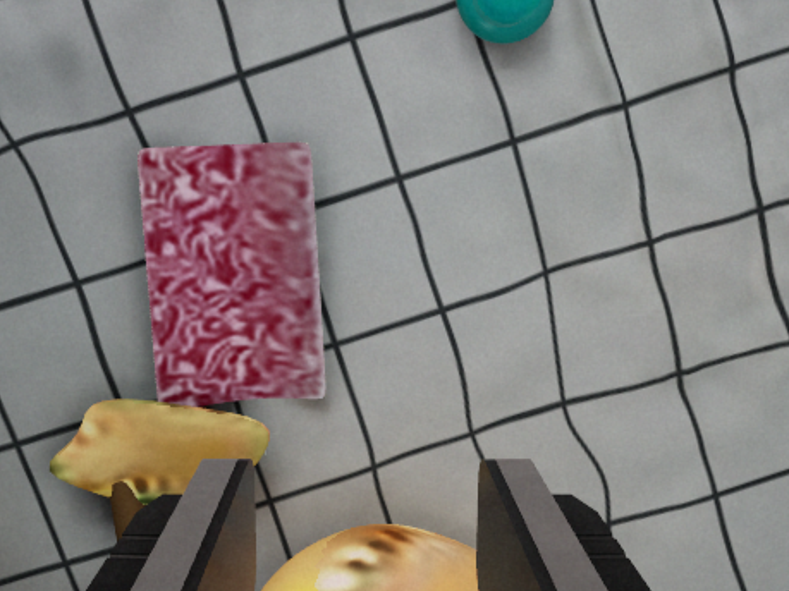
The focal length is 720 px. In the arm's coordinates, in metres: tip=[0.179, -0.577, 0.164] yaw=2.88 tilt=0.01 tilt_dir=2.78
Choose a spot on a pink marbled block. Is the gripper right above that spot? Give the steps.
Pink marbled block: pixel (200, 232)
Going straight down, the gripper lands at: (357, 306)
Error right in the image ~ -0.051 m
Error up in the image ~ 0.026 m
Image right, in the arm's axes = (cos(yaw), sin(yaw)) = (cos(2.88), sin(2.88)) = (-0.966, 0.259)
Image up, in the arm's axes = (-sin(yaw), cos(yaw)) = (-0.259, -0.966)
Move = error right * image right + error up * image up = -0.051 * (-0.966, 0.259) + 0.026 * (-0.259, -0.966) = (0.043, -0.038) m
Goal = tip + move = (0.179, -0.577) + (0.043, -0.038) = (0.222, -0.615) m
Distance to move = sqrt(0.043**2 + (-0.038)**2) = 0.057 m
Lined up (within 0.02 m)? 0.057 >= 0.02, so no
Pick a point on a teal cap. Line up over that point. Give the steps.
Teal cap: pixel (509, 2)
Going straight down, the gripper lands at: (357, 306)
Error right in the image ~ 0.046 m
Error up in the image ~ 0.097 m
Image right, in the arm's axes = (cos(yaw), sin(yaw)) = (cos(2.88), sin(2.88)) = (-0.966, 0.259)
Image up, in the arm's axes = (-sin(yaw), cos(yaw)) = (-0.259, -0.966)
Move = error right * image right + error up * image up = 0.046 * (-0.966, 0.259) + 0.097 * (-0.259, -0.966) = (-0.070, -0.082) m
Goal = tip + move = (0.179, -0.577) + (-0.070, -0.082) = (0.109, -0.659) m
Distance to move = sqrt((-0.070)**2 + (-0.082)**2) = 0.108 m
Already lined up (within 0.02 m)? 0.108 >= 0.02, so no
